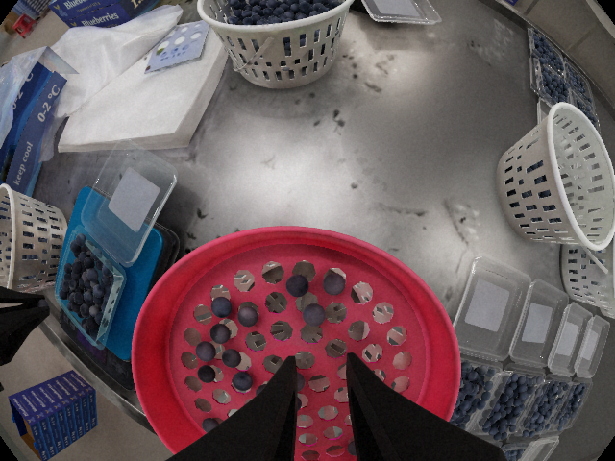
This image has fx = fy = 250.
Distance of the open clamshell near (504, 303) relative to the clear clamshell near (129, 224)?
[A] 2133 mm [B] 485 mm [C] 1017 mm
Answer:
B
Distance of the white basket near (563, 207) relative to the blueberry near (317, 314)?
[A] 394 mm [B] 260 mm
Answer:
B
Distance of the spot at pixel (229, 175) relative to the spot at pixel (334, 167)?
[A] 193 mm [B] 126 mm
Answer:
B
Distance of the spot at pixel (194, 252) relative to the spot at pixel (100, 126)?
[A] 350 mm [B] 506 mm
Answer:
A
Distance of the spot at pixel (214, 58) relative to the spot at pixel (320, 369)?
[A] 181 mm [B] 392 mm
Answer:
B
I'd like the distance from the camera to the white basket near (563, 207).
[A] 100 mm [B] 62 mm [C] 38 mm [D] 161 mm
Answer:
D
